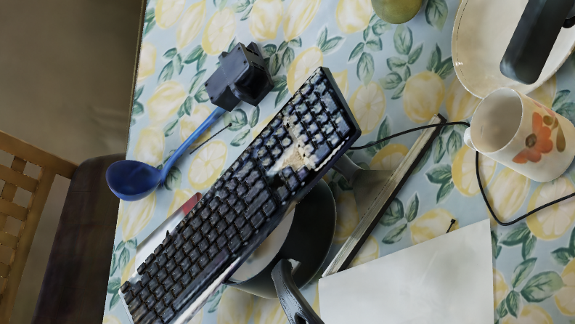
[request] Along the viewing direction, how far away is the black pan at pixel (319,203) in metres? A rough figure will do.
[reply] 2.3 meters.
[request] Estimate the camera's range to the black keyboard at pixel (208,255). Report lengths in metres. A rough figure will do.
[reply] 2.4 meters.
[request] Need depth of the white paper at pixel (400,316) from the camera. Report lengths in metres. A rough figure will do.
[reply] 2.2 meters.
[request] Is the blue ladle at pixel (129,179) or the white mug at pixel (507,130) the nearer one?
[reply] The white mug.
[request] How much distance separates the camera from the spot at (289,245) in metres? A rough figure will do.
[reply] 2.3 meters.
[request] Please tell me the depth of the spot at (541,199) as seen from the camera. Report lengths in metres. A rough figure will do.
[reply] 2.1 meters.
